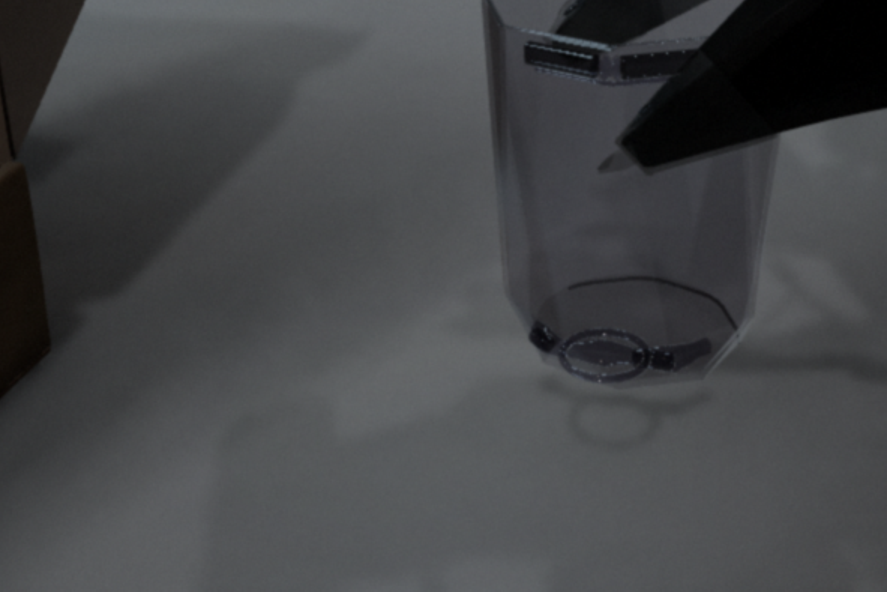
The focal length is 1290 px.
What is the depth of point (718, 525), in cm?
30.5
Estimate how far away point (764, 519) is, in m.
0.306
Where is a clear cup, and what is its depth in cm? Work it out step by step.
Pixel: (673, 286)
Endpoints: (495, 181), (777, 159)
Size in pixels = √((777 - 495)² + (181 - 159)²) = 283 px
Actual size ≈ 7.3 cm
Distance from the camera = focal length × actual size / size in pixels = 1290 × 7.3 / 283 = 33.3 cm
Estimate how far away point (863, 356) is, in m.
0.366
